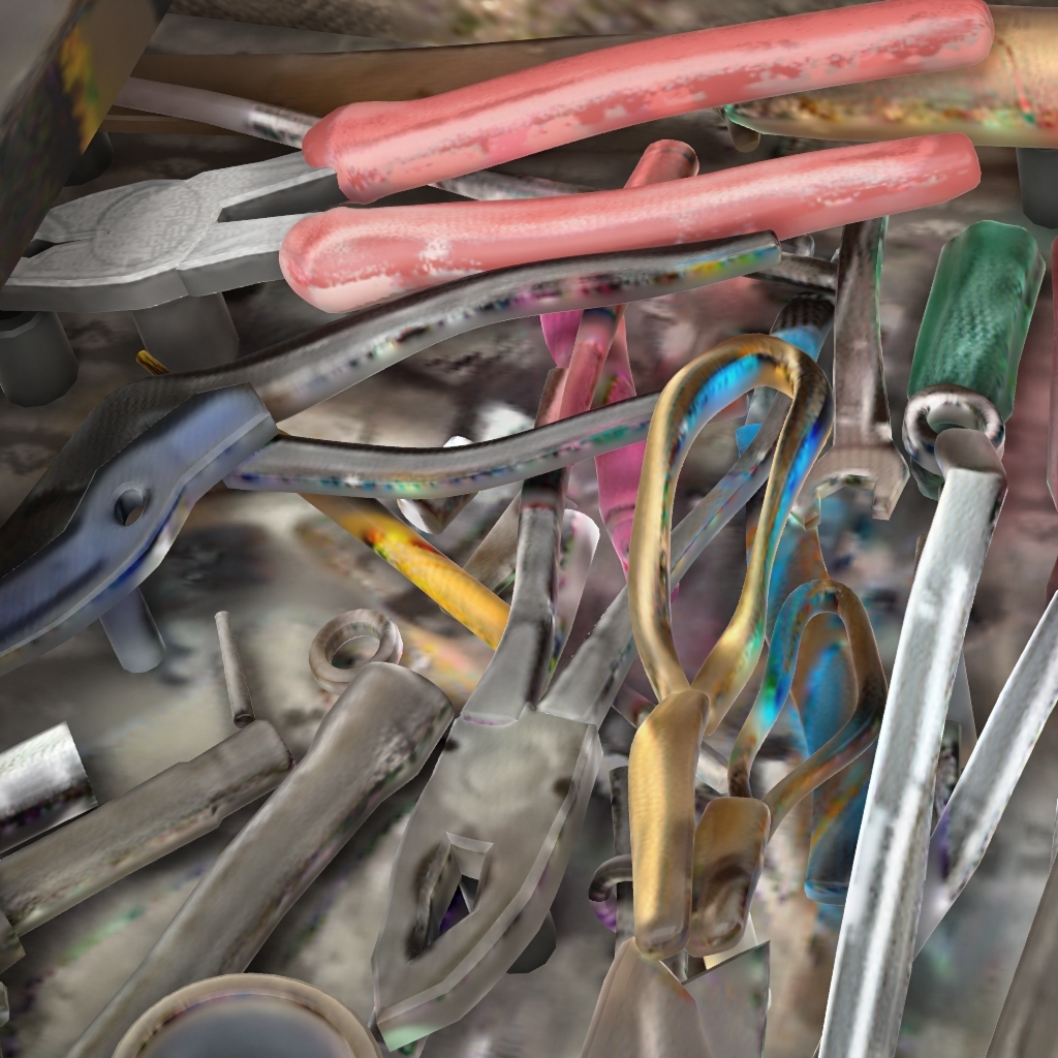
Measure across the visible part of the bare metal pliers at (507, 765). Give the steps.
Actual size ≈ 2.9 cm
Edge pixels: (444, 744), (590, 794)
Size in the image = √((590 − 444)² + (794 − 744)²) = 154 px
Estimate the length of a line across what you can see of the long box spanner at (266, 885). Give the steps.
Actual size ≈ 1.6 cm
Edge pixels: (222, 851), (292, 905)
Size in the image = √((292 − 222)² + (905 − 851)²) = 88 px
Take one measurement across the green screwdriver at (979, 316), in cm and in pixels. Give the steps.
Actual size ≈ 2.1 cm
Edge pixels: (926, 305), (1029, 328)
Size in the image = √((1029 − 926)² + (328 − 305)²) = 106 px
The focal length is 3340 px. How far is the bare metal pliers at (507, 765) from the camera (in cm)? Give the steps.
Distance from the camera = focal length × actual size / size in the image = 3340 × 2.9 / 154 = 62.9 cm
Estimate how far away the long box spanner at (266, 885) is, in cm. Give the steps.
Distance from the camera = focal length × actual size / size in the image = 3340 × 1.6 / 88 = 60.7 cm
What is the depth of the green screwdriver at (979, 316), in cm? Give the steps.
Distance from the camera = focal length × actual size / size in the image = 3340 × 2.1 / 106 = 66.2 cm
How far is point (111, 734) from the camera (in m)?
0.67
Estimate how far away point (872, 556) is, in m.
0.66
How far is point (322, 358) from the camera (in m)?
0.67
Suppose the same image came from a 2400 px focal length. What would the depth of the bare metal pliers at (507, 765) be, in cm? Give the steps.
Distance from the camera = focal length × actual size / size in the image = 2400 × 2.9 / 154 = 45.2 cm
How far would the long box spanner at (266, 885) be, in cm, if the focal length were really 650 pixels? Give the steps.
Distance from the camera = focal length × actual size / size in the image = 650 × 1.6 / 88 = 11.8 cm
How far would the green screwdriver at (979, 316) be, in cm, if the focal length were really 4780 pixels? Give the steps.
Distance from the camera = focal length × actual size / size in the image = 4780 × 2.1 / 106 = 94.7 cm
